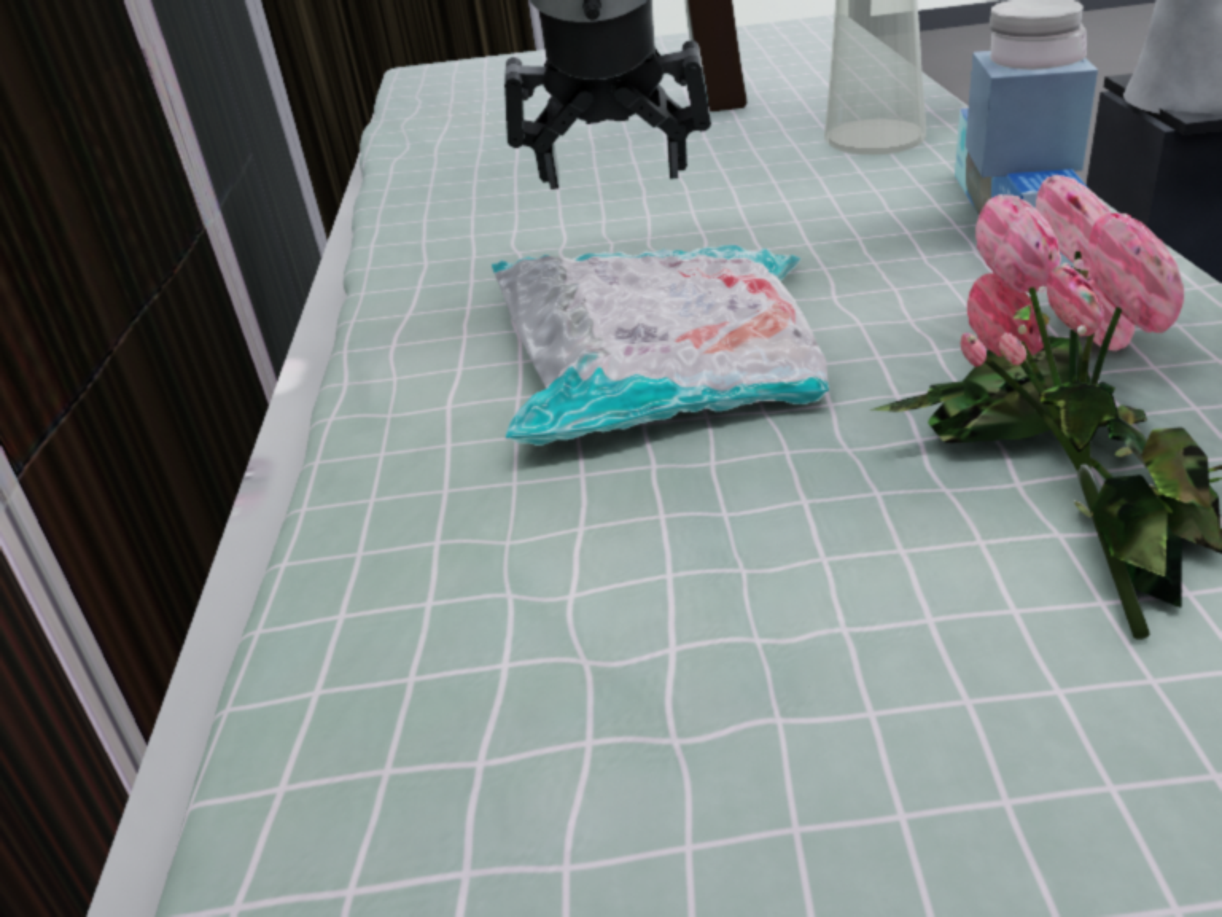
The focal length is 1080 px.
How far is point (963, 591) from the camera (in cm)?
51.2
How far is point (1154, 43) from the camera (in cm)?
103.0
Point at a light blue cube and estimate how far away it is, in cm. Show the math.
Pixel: (1049, 101)
Edge pixels: (967, 113), (1089, 123)
Size in pixels = √((1089 − 967)² + (123 − 113)²) = 122 px
Physical size ≈ 9.3 cm
Depth = focal length × physical size / size in pixels = 1080 × 9.3 / 122 = 82.3 cm
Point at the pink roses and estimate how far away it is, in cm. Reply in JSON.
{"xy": [1141, 524], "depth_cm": 50.6}
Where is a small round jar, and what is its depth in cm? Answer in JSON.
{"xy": [1012, 48], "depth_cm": 75.7}
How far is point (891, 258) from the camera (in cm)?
82.8
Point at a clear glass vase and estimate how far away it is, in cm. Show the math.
Pixel: (863, 99)
Edge pixels: (829, 77), (922, 77)
Size in pixels = 922 − 829 = 93 px
Physical size ≈ 8.5 cm
Depth = focal length × physical size / size in pixels = 1080 × 8.5 / 93 = 98.7 cm
